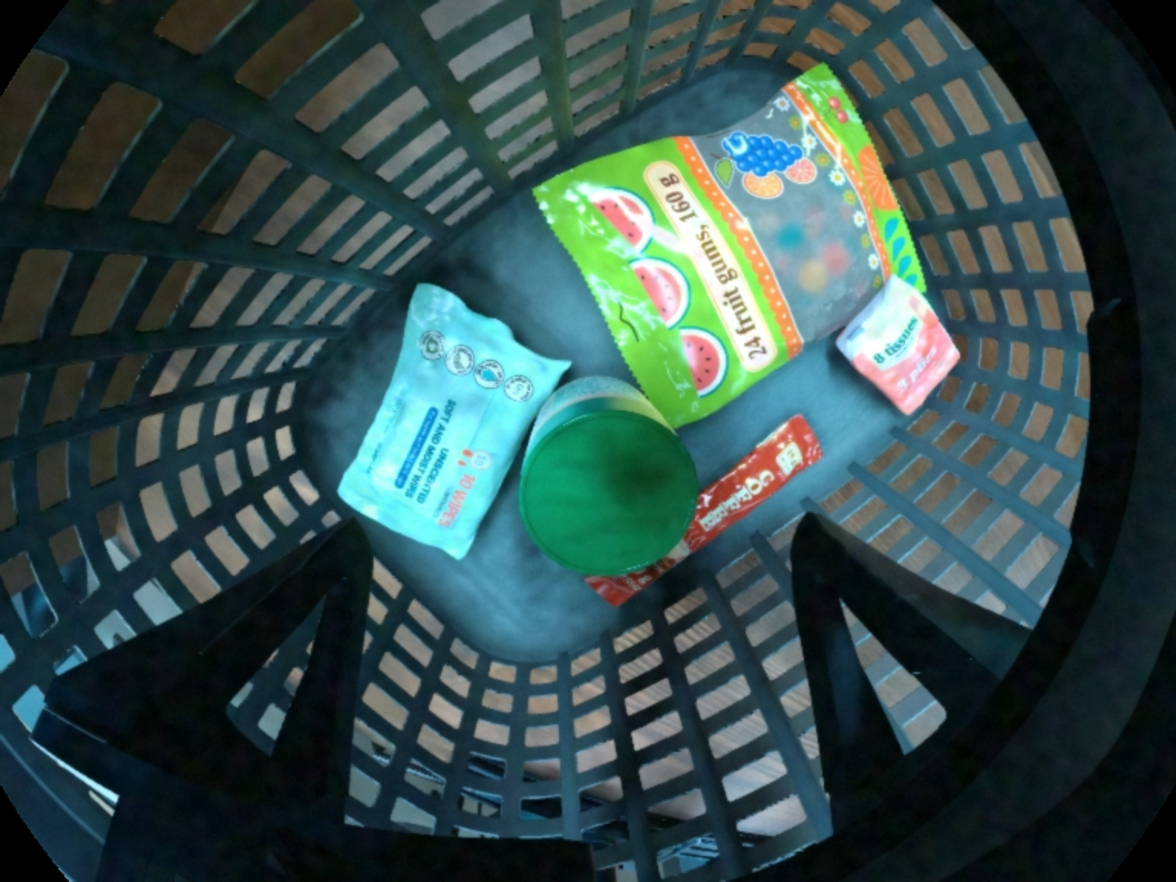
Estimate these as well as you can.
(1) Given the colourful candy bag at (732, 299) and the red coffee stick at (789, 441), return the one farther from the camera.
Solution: red coffee stick
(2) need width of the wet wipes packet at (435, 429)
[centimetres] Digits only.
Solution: 7.1
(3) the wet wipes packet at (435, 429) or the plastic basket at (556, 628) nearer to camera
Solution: wet wipes packet
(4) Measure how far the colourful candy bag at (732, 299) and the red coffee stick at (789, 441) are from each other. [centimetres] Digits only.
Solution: 8.8
